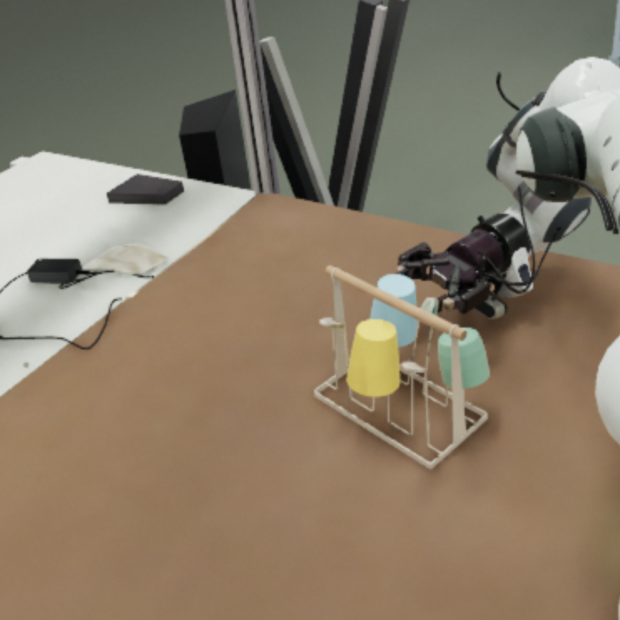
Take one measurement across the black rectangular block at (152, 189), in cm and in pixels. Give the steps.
Physical span: about 15.1 cm
Opposite edges: (113, 188), (183, 190)
Span in the image = sqrt((183 - 113)^2 + (190 - 188)^2) = 70 px
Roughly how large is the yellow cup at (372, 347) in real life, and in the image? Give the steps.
Physical span: about 10.1 cm
Opposite edges: (372, 319), (372, 396)
Span in the image = 396 - 319 = 77 px
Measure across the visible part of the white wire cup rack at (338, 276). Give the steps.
Physical span: about 26.7 cm
Opposite edges: (327, 317), (487, 418)
Span in the image = sqrt((487 - 327)^2 + (418 - 317)^2) = 189 px
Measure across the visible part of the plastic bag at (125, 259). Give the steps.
Physical span: about 14.0 cm
Opposite edges: (95, 259), (166, 259)
Span in the image = 166 - 95 = 71 px
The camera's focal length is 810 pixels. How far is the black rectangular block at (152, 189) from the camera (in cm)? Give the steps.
Distance = focal length * physical span / span in the image = 810 * 15.1 / 70 = 174.7 cm
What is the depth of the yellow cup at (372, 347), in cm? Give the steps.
Distance = focal length * physical span / span in the image = 810 * 10.1 / 77 = 106.2 cm
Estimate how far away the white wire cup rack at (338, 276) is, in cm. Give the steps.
Distance = focal length * physical span / span in the image = 810 * 26.7 / 189 = 114.4 cm
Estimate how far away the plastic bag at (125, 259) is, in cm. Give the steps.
Distance = focal length * physical span / span in the image = 810 * 14.0 / 71 = 159.7 cm
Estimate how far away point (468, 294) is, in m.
1.179
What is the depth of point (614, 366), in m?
0.631
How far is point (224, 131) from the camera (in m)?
2.222
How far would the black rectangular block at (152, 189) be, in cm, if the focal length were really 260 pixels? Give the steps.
Distance = focal length * physical span / span in the image = 260 * 15.1 / 70 = 56.1 cm
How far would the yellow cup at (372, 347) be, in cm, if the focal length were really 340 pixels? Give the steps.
Distance = focal length * physical span / span in the image = 340 * 10.1 / 77 = 44.6 cm
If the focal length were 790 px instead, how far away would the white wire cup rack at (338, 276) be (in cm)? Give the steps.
Distance = focal length * physical span / span in the image = 790 * 26.7 / 189 = 111.6 cm
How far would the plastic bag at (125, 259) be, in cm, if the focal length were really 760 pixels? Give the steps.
Distance = focal length * physical span / span in the image = 760 * 14.0 / 71 = 149.9 cm
